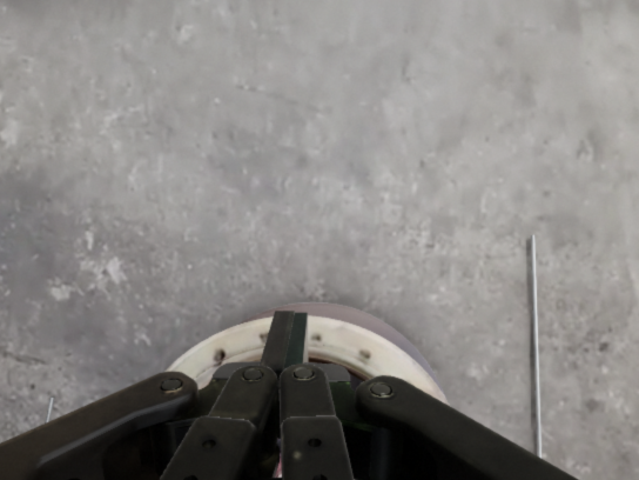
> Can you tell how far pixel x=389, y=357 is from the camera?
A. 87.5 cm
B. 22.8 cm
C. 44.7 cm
B.
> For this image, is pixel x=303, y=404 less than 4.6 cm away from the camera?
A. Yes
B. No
B.
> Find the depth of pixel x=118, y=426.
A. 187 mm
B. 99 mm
B.
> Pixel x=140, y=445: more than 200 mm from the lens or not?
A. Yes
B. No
B.
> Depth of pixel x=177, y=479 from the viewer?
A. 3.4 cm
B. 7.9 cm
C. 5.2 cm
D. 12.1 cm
B.
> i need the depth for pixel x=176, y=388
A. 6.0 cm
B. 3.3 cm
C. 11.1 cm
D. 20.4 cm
C.
